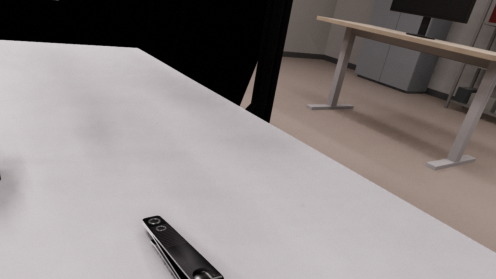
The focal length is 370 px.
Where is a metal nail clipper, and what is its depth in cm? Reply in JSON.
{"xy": [192, 272], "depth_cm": 12.9}
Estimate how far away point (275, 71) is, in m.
1.479
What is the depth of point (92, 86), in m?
0.341
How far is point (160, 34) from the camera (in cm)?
136.1
